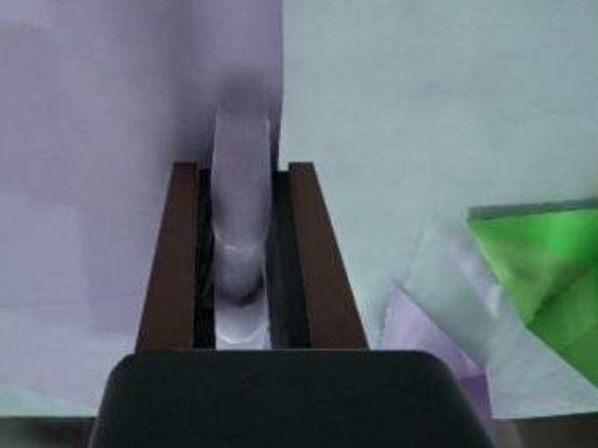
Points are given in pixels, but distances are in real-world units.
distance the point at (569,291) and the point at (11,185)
Approximately 194 millimetres

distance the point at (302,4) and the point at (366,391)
Approximately 132 millimetres

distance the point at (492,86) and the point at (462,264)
Approximately 74 millimetres

